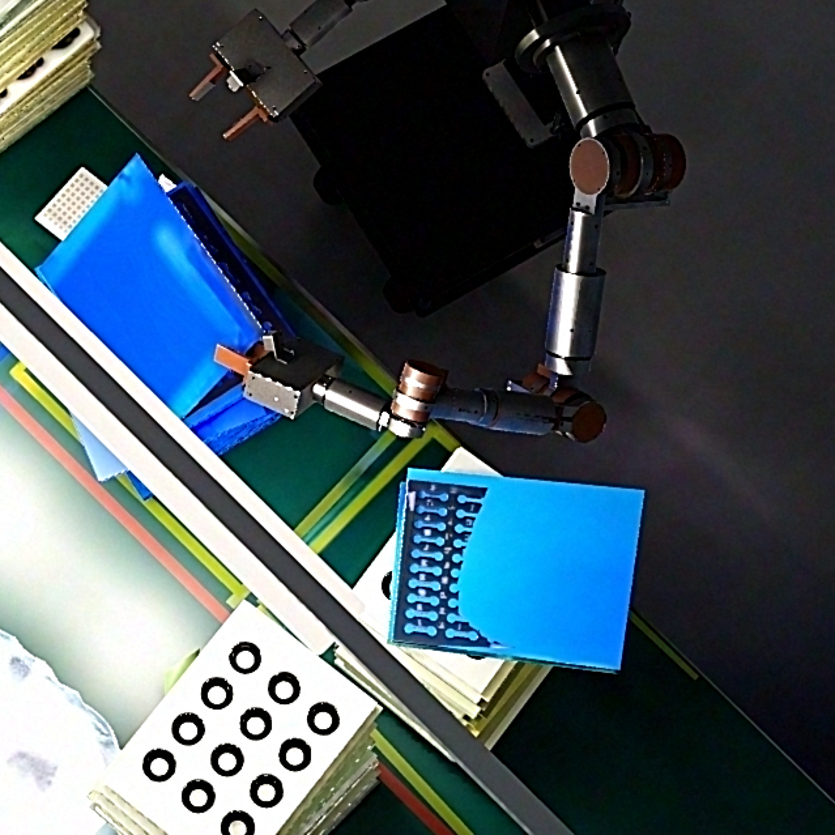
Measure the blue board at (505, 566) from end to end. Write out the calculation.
Real span ≈ 34.2 cm
Opposite edges: (394, 552), (632, 582)
Span in the image = √((632 − 394)² + (582 − 552)²) = 240 px
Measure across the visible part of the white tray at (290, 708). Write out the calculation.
Real span ≈ 24.7 cm
Opposite edges: (172, 690), (310, 800)
Span in the image = √((310 − 172)² + (800 − 690)²) = 176 px
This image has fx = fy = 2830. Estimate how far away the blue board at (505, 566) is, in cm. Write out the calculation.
Depth = focal length × real span ÷ span in the image = 2830 × 34.2 ÷ 240 = 403.3 cm
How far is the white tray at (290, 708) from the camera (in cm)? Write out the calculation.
Depth = focal length × real span ÷ span in the image = 2830 × 24.7 ÷ 176 = 397.2 cm
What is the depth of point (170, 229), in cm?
410.1
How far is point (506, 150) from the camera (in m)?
5.068
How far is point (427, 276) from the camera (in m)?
4.990
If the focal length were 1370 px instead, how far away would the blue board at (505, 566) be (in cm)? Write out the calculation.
Depth = focal length × real span ÷ span in the image = 1370 × 34.2 ÷ 240 = 195.2 cm
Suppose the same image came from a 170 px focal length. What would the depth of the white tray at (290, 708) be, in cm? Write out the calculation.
Depth = focal length × real span ÷ span in the image = 170 × 24.7 ÷ 176 = 23.9 cm
